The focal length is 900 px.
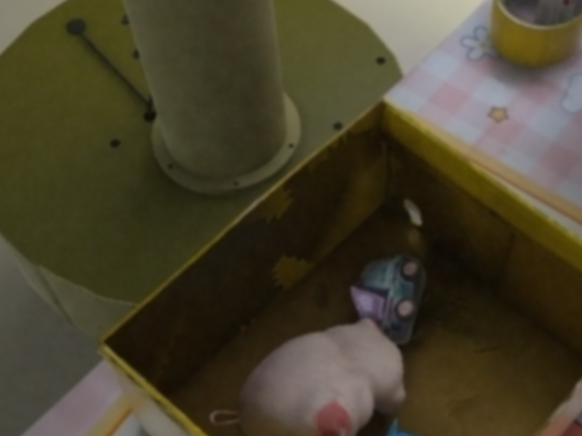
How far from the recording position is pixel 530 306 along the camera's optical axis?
60.3cm

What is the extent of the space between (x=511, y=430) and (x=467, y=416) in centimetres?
3.0

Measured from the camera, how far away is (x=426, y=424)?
22.66 inches

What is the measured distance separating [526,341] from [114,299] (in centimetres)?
59.2

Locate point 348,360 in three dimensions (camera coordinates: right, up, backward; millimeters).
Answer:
(35, -86, -539)

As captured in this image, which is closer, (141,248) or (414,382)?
(414,382)

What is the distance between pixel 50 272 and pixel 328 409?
66.7 cm

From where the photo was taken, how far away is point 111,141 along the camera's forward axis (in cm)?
119.7

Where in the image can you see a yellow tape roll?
(542,43)

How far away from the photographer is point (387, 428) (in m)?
0.576

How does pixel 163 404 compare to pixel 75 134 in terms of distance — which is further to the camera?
pixel 75 134

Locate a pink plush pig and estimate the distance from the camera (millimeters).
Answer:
[285, 414], 514 millimeters

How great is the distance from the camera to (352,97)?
121.4 centimetres

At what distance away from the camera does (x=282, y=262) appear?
0.607 m

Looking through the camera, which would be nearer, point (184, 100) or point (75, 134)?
point (184, 100)

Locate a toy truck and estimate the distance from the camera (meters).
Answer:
[404,290], 0.586 meters

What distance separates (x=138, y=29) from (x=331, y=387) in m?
0.564

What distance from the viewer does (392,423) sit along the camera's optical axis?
578 millimetres

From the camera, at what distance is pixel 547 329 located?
606 mm

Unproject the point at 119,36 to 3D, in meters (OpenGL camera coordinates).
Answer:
(-0.238, 0.254, -1.301)
